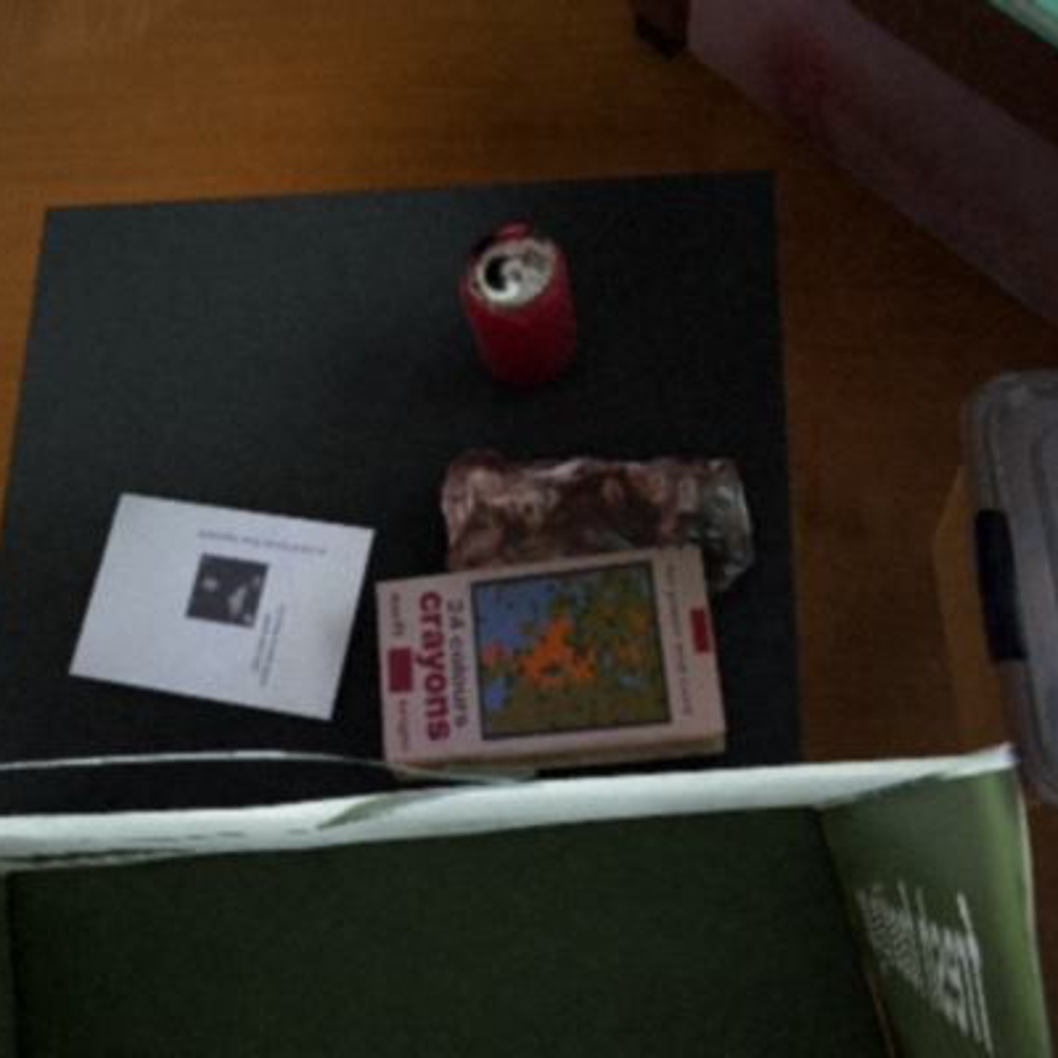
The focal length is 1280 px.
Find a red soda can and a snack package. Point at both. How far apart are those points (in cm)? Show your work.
Red soda can: pixel (511, 294), depth ≈ 77.1 cm
Snack package: pixel (699, 493), depth ≈ 78.5 cm
Gap in the image plane ≈ 16.7 cm
Depth gap = 78.5 - 77.1 = 1.4 cm
Total distance = sqrt(gap in the image plane^2 + depth gap^2) = sqrt(16.7^2 + 1.4^2) = 16.8 cm
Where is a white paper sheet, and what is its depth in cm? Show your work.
Position in the image: (265, 609)
Opposite edges: (95, 579), (351, 625)
Span in the image = sqrt((351 - 95)^2 + (625 - 579)^2) = 260 px
True span ≈ 18.5 cm
Depth = focal length * true span / span in the image = 1280 * 18.5 / 260 = 91.1 cm
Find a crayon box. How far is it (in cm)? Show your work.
Position in the image: (588, 667)
Opposite edges: (381, 680), (713, 647)
Span in the image = sqrt((713 - 381)^2 + (680 - 647)^2) = 334 px
True span ≈ 20.2 cm
Depth = focal length * true span / span in the image = 1280 * 20.2 / 334 = 77.4 cm
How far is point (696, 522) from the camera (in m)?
0.78
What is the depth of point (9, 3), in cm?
166.8
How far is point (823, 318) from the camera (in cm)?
136.1
